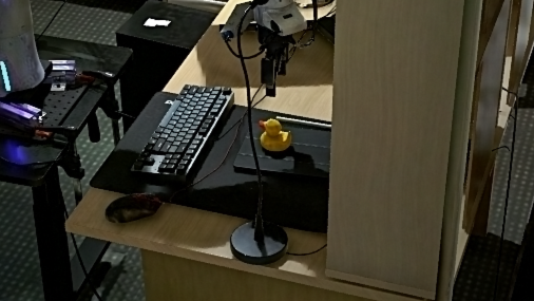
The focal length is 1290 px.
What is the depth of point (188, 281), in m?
2.74
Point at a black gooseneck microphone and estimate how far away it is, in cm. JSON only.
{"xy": [250, 241], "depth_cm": 265.2}
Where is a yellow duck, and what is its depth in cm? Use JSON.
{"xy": [279, 143], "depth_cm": 290.6}
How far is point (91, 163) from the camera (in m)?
4.19
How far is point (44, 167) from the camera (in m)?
2.94
